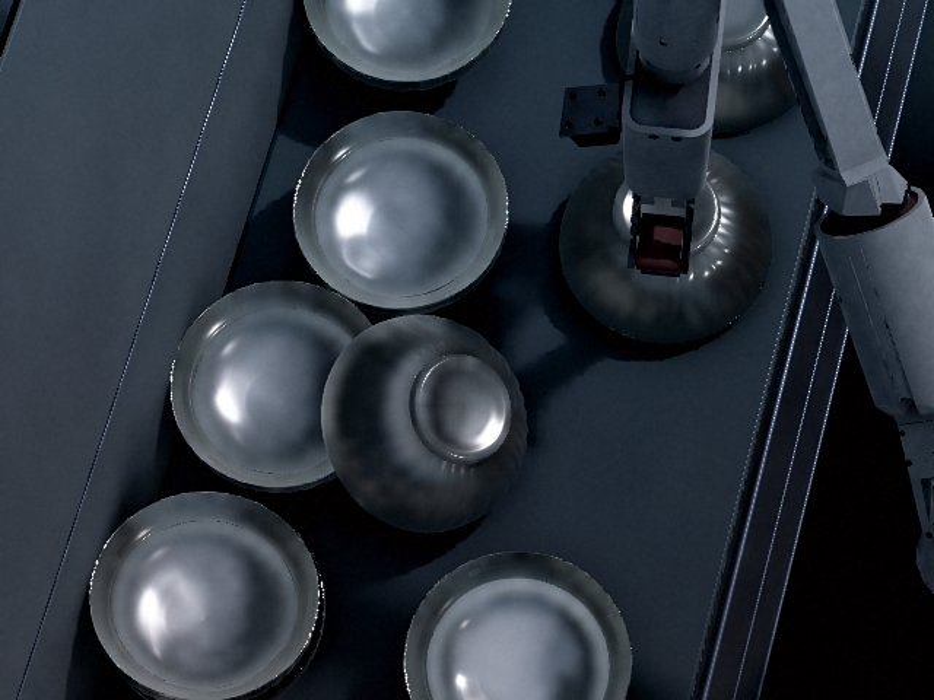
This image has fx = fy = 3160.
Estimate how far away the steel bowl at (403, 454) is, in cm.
165.2
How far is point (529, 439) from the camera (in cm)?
170.3
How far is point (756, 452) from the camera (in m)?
1.700
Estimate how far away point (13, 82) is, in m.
1.330
